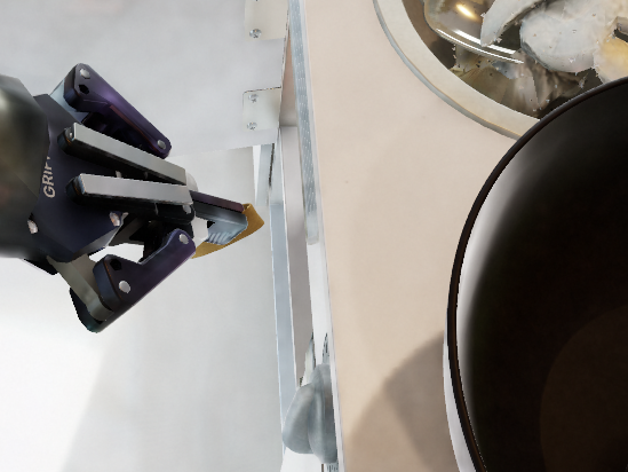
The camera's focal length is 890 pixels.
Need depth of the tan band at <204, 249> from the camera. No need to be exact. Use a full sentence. The camera sees the tan band at <204, 249> at a depth of 46 cm.
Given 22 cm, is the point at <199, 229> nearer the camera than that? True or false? False.
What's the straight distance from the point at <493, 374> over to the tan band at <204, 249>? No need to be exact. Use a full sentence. The distance separating the point at <493, 374> and the tan band at <204, 249> is roughly 24 cm.
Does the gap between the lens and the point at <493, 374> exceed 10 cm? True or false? True.
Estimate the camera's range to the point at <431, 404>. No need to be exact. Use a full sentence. In this image, the depth of the point at <431, 404> is roughly 28 cm.
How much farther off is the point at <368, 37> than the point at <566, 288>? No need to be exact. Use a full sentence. The depth gap between the point at <566, 288> and the farther point at <368, 37> is 9 cm.
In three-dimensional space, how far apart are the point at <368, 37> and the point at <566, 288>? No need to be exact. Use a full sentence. The estimated distance from the point at <566, 288> to the point at <368, 37> is 14 cm.
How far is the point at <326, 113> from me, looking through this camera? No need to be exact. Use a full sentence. The point at <326, 113> lies at roughly 33 cm from the camera.
